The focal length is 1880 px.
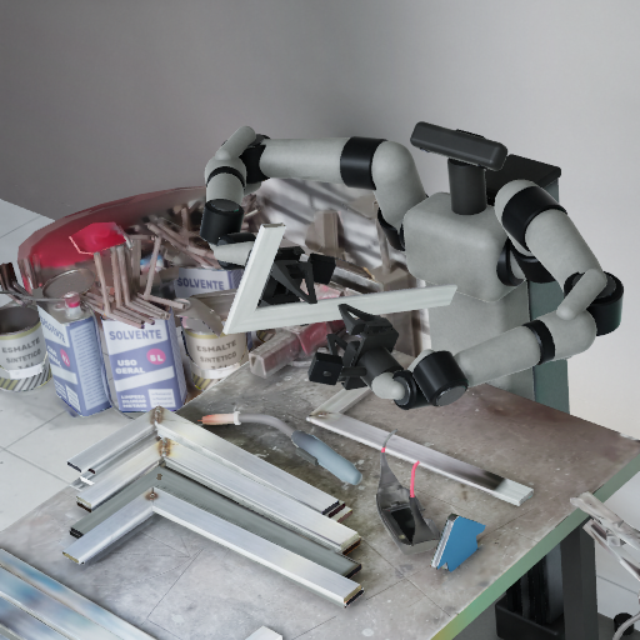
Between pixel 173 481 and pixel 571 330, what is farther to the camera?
pixel 173 481

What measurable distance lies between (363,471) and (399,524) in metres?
0.171

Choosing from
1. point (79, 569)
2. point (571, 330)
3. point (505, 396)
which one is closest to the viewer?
point (571, 330)

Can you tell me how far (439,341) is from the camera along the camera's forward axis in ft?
10.682

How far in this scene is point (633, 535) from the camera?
2855 mm

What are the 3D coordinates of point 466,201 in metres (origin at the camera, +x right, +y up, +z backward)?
(0.240, 0.193, -3.078)

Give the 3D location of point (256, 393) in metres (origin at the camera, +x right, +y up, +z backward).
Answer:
(-0.110, -0.127, -3.267)

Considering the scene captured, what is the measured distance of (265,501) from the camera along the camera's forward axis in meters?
2.944

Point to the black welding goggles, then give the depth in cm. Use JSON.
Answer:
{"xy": [390, 500], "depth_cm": 294.0}

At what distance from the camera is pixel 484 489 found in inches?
116.03

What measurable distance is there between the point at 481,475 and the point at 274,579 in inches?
15.11

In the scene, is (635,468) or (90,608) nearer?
(90,608)

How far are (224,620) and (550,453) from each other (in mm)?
618

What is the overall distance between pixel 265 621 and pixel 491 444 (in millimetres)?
534

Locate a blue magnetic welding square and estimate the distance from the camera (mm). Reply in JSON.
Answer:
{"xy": [460, 530], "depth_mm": 2783}

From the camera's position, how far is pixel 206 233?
9.784ft

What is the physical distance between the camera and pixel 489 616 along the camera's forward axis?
3.790 metres

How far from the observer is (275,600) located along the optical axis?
109.65 inches

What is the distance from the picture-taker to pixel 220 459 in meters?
3.063
